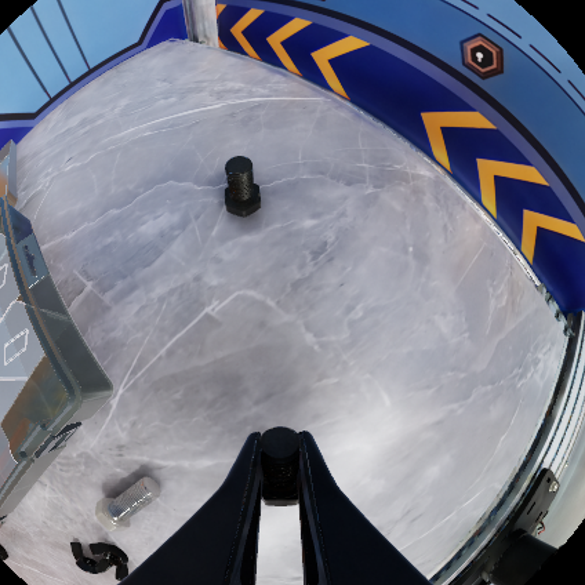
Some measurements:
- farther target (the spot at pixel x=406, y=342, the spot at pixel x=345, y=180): spot at pixel x=345, y=180
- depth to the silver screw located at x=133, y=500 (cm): 10.1
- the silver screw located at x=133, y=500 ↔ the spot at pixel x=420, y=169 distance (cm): 33.3
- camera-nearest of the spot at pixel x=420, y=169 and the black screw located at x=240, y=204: black screw located at x=240, y=204
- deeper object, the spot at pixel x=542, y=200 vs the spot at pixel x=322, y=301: spot at pixel x=542, y=200
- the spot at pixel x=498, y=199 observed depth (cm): 23.6
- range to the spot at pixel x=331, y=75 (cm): 26.2
